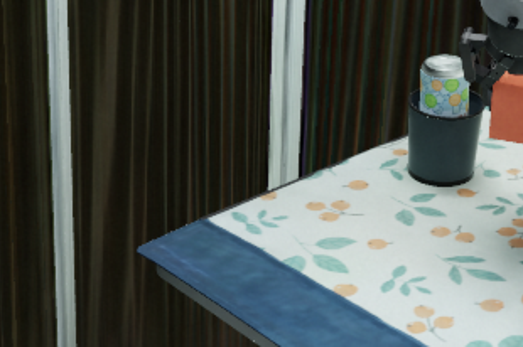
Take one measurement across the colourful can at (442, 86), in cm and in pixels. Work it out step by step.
Physical span ≈ 5.7 cm
Edges: (420, 86), (469, 86)
Span in pixels = 469 − 420 = 49 px
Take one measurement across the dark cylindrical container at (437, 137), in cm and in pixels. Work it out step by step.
Physical span ≈ 8.3 cm
Edges: (408, 136), (479, 139)
Span in pixels = √((479 − 408)² + (139 − 136)²) = 71 px
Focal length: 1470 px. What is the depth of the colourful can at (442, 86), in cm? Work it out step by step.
Distance from the camera = focal length × physical span ÷ span in pixels = 1470 × 5.7 ÷ 49 = 171.0 cm
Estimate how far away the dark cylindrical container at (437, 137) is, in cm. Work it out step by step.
Distance from the camera = focal length × physical span ÷ span in pixels = 1470 × 8.3 ÷ 71 = 171.8 cm
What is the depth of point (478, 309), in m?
1.49
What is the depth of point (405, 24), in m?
2.38
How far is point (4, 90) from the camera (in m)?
1.61
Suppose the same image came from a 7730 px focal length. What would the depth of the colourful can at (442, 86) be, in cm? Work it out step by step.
Distance from the camera = focal length × physical span ÷ span in pixels = 7730 × 5.7 ÷ 49 = 899.2 cm
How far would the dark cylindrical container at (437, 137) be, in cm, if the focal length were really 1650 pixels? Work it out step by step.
Distance from the camera = focal length × physical span ÷ span in pixels = 1650 × 8.3 ÷ 71 = 192.9 cm
